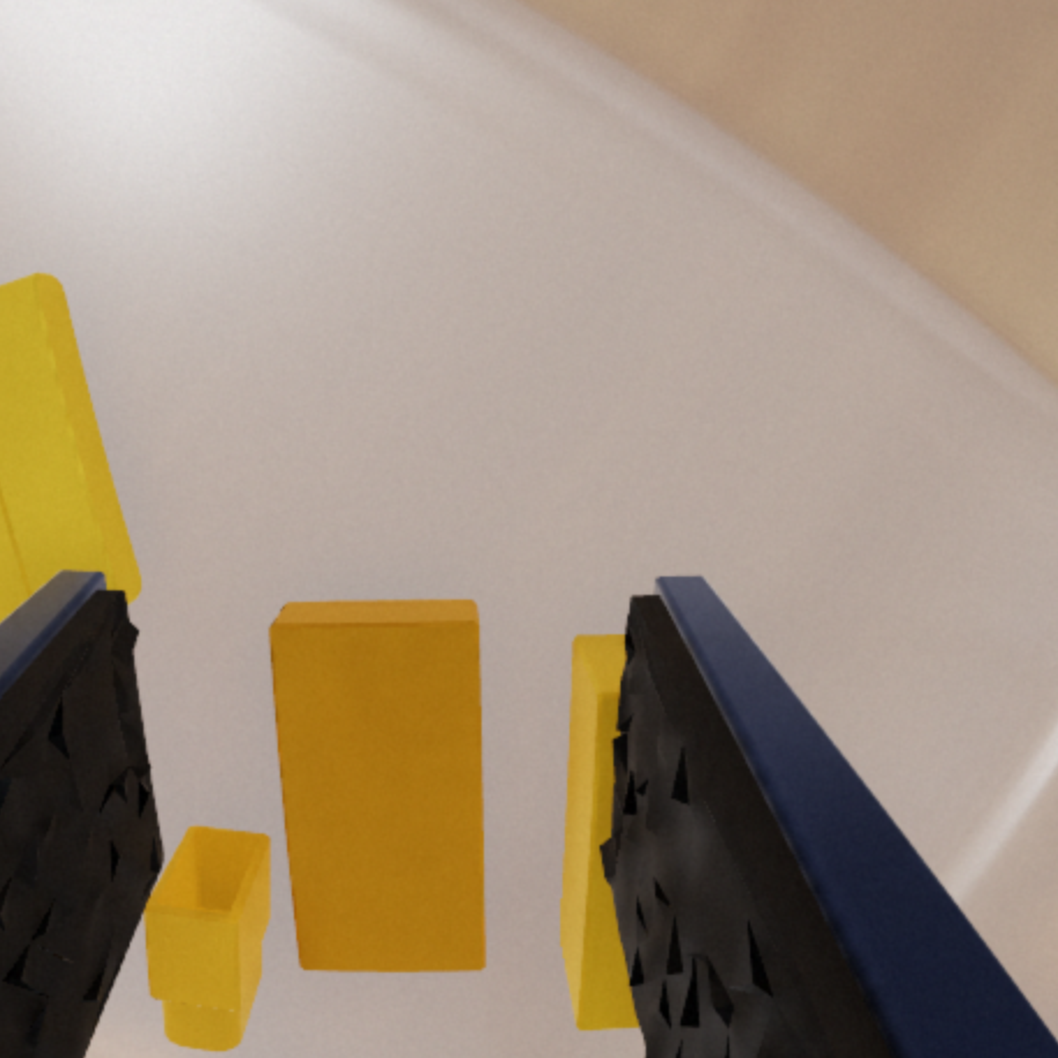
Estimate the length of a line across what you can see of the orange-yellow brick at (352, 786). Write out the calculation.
Actual span ≈ 2.0 cm
Edges: (282, 788), (483, 784)
Span in the image = √((483 − 282)² + (788 − 784)²) = 201 px
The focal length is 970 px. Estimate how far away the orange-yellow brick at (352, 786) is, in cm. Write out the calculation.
Depth = focal length × actual span ÷ span in the image = 970 × 2.0 ÷ 201 = 9.7 cm
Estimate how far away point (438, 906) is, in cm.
9.3
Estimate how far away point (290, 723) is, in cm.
9.1
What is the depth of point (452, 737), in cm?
9.1
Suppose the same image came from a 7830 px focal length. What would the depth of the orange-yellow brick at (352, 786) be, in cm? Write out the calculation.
Depth = focal length × actual span ÷ span in the image = 7830 × 2.0 ÷ 201 = 77.9 cm
